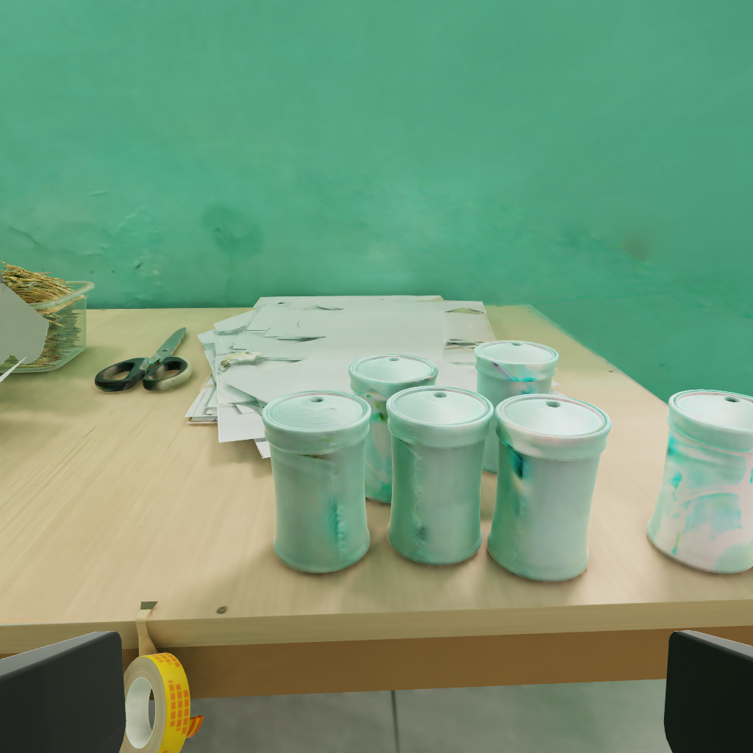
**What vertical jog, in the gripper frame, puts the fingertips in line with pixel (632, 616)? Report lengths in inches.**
down by 3.7 in

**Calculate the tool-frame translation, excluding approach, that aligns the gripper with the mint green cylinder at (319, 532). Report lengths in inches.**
left by 1.2 in and down by 2.3 in

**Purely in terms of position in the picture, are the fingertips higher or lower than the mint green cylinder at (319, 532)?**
lower

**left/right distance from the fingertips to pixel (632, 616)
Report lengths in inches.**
right by 4.5 in

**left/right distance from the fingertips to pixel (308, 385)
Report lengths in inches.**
left by 2.2 in

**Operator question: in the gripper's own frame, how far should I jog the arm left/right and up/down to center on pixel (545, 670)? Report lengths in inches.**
right by 3.2 in and down by 5.1 in

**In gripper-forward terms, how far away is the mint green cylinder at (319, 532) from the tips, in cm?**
19.1 cm

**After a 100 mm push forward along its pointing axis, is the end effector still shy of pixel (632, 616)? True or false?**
true

